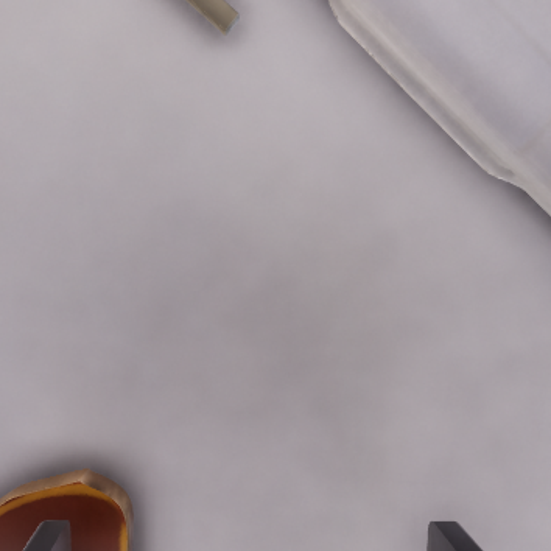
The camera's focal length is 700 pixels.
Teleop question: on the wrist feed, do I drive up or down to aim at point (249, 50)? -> Up
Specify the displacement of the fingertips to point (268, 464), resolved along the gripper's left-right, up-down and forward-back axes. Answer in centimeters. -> 0.6 centimeters right, 1.6 centimeters up and 1.4 centimeters forward
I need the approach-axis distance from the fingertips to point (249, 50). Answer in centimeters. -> Approx. 1.3 centimeters
